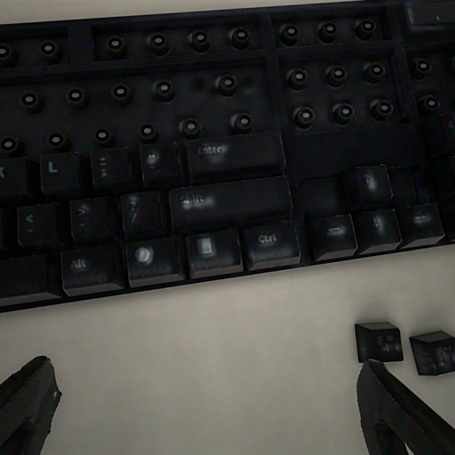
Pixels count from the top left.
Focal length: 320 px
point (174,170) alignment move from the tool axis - 0.015 meters left and 0.041 meters up
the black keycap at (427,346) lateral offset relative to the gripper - 0.095 meters right
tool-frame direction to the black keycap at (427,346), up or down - down
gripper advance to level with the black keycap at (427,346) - 0.033 meters
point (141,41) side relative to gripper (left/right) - left
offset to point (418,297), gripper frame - 0.099 meters right, 0.021 meters down and 0.053 meters forward
